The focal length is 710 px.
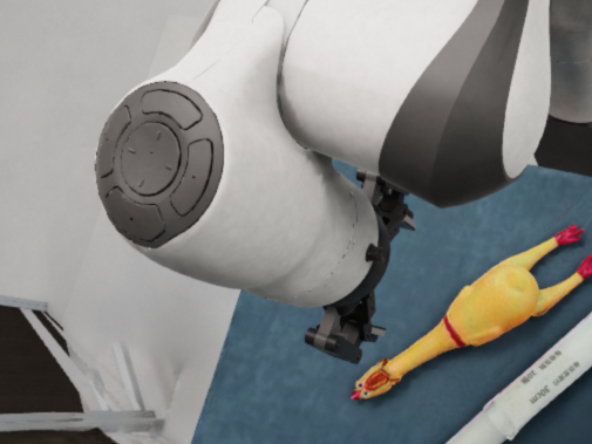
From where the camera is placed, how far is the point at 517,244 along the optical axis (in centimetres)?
85.7

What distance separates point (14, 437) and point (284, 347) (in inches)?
29.70

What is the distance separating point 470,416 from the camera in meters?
0.84

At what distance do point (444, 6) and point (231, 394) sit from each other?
2.510ft

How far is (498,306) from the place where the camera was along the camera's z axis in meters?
0.79

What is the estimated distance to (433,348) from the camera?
33.21 inches

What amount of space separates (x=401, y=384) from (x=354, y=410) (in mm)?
68

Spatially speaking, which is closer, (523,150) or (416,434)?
(523,150)

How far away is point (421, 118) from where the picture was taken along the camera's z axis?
29.8 cm

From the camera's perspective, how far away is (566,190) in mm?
844

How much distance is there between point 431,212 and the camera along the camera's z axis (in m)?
0.91

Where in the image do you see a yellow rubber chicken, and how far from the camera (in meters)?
(474, 326), 0.811 meters

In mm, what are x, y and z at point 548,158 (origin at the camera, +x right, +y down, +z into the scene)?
(381, -95, 1044)

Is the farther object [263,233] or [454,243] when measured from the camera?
[454,243]

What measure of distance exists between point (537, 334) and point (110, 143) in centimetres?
64.5

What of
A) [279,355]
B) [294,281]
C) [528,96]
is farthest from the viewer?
[279,355]

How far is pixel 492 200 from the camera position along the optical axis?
881 millimetres

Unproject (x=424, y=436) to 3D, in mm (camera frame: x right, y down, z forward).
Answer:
(154, 254, 857)
